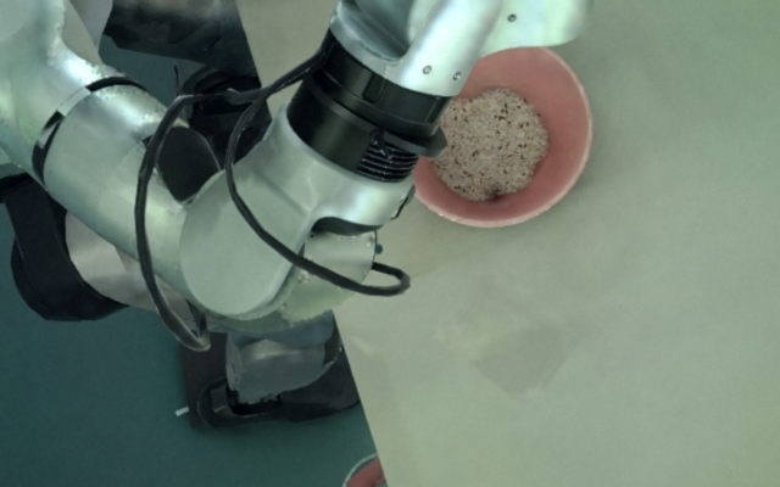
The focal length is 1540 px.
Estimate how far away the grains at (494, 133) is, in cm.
106.2
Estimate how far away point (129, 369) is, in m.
1.81
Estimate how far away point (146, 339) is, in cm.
181.8
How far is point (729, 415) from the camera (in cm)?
100.7
